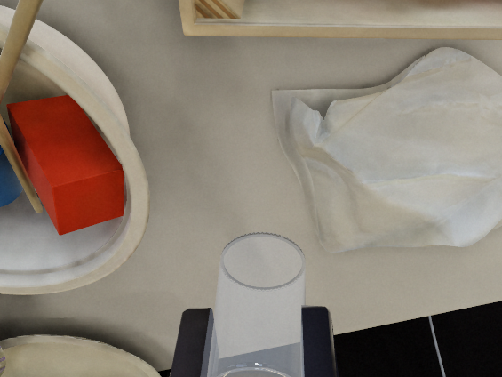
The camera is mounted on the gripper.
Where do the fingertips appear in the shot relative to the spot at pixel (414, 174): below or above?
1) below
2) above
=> 1
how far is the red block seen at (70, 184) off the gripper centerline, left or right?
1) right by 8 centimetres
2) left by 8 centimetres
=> 2
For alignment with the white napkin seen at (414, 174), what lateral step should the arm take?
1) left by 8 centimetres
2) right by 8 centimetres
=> 2
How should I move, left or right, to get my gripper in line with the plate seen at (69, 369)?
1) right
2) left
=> 2
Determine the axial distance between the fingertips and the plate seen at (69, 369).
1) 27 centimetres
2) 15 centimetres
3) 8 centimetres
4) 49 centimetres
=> 2
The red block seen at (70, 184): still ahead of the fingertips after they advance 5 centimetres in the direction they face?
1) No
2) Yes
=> 2
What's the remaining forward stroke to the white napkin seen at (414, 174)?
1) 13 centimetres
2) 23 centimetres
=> 1
